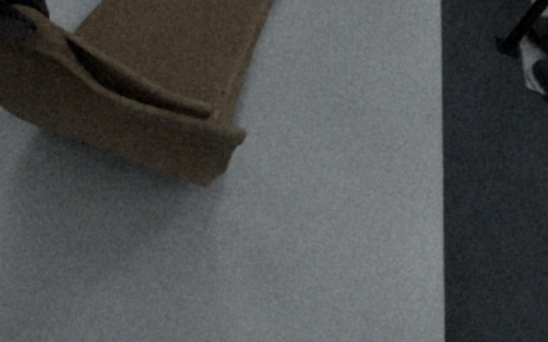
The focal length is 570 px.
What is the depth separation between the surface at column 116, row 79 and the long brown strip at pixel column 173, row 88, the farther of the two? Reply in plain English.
It's 25.3 cm deeper.
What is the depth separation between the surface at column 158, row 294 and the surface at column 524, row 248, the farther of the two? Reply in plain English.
It's 130.5 cm deeper.
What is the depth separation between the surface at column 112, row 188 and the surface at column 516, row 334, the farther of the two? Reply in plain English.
It's 104.2 cm deeper.
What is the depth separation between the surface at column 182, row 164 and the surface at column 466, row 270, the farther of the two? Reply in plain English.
It's 122.1 cm deeper.
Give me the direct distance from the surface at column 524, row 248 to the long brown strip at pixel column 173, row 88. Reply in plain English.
Straight line: 150.2 cm.
